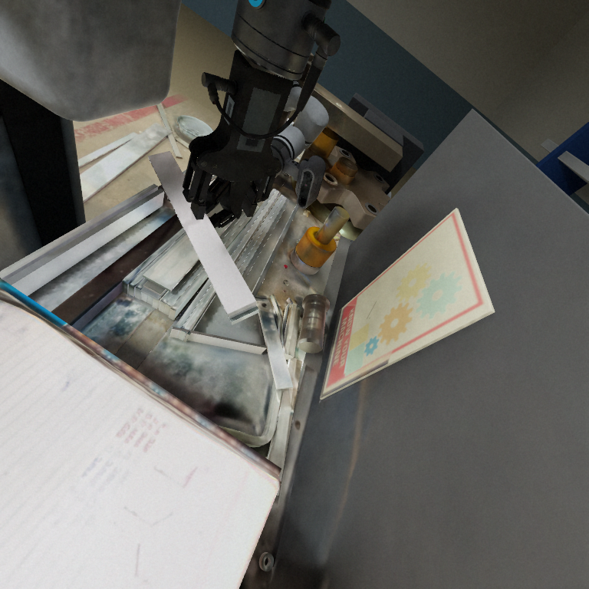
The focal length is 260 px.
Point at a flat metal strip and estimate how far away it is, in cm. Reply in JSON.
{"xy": [176, 258], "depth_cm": 45.9}
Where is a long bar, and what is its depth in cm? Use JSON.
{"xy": [254, 225], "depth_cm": 63.0}
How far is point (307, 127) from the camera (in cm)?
54.8
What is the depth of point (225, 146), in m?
0.230
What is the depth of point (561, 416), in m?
0.161
